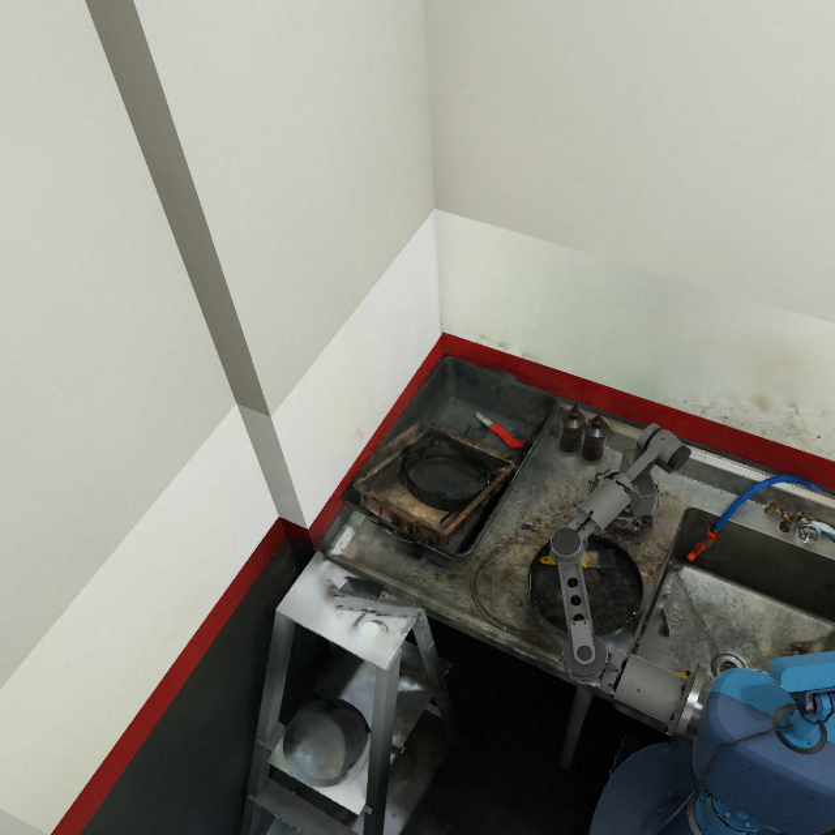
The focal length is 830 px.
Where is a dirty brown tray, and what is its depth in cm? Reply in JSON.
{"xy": [418, 519], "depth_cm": 195.5}
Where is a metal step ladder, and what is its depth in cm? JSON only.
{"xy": [385, 686], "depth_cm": 189.4}
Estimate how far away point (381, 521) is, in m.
2.06
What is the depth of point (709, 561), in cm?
233.6
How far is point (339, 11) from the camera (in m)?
1.40
